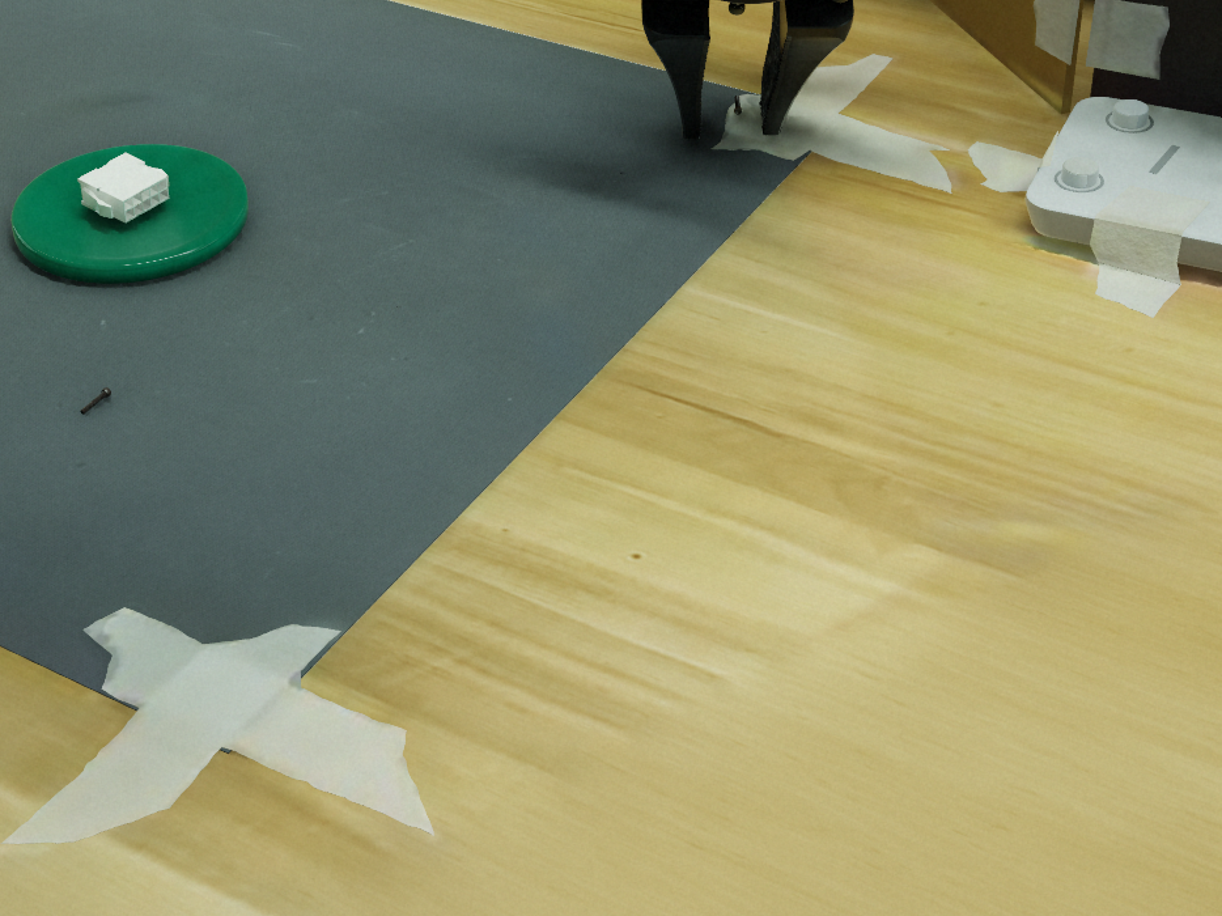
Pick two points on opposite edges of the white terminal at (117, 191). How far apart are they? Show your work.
True size: about 3.1 cm
Edges: (88, 207), (160, 168)
Size in pixels = sqrt((160 - 88)^2 + (207 - 168)^2) = 82 px
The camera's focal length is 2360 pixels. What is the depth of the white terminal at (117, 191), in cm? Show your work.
Depth = focal length * true size / size in pixels = 2360 * 3.1 / 82 = 89.2 cm
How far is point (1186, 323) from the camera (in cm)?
79.3
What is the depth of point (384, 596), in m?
0.707
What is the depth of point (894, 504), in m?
0.726
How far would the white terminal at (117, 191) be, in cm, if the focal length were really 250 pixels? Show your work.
Depth = focal length * true size / size in pixels = 250 * 3.1 / 82 = 9.5 cm
